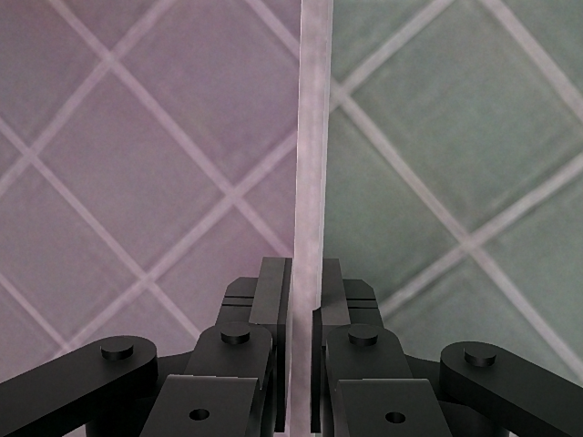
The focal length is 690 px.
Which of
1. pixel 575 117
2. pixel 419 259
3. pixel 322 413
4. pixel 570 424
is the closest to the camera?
pixel 570 424

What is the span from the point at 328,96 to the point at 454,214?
2.46 inches

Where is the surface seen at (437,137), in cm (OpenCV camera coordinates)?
(3.4, -1.9, 16.1)

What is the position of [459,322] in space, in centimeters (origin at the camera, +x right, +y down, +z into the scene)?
(4.2, 2.6, 17.4)

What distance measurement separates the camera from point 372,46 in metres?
0.159

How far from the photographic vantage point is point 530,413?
94 millimetres

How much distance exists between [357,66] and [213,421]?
0.102 meters

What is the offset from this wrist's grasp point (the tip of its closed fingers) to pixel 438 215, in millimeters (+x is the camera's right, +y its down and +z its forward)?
(34, -21, 14)

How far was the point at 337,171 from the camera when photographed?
17.1 centimetres

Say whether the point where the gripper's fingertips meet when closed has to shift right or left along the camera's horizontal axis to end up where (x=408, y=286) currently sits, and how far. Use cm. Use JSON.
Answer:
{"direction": "right", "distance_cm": 2.8}

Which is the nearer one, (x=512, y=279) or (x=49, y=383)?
(x=49, y=383)

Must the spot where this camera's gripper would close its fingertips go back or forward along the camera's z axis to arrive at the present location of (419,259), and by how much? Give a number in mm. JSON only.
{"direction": "forward", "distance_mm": 19}

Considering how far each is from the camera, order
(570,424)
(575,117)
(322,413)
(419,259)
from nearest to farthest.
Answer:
(570,424) < (322,413) < (575,117) < (419,259)

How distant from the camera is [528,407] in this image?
9.5 centimetres

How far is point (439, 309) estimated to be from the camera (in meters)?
0.174

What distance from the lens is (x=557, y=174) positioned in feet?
0.512

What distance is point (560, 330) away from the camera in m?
0.167

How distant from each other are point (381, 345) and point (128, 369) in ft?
0.130

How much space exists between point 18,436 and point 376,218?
103 mm

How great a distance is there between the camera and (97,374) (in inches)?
4.04

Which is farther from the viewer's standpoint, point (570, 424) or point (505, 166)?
point (505, 166)

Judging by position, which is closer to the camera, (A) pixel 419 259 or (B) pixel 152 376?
(B) pixel 152 376

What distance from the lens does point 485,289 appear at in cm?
16.9

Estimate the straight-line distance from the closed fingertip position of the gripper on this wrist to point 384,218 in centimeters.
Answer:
3.4

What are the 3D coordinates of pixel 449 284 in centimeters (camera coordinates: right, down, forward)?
(3.9, 1.6, 17.2)
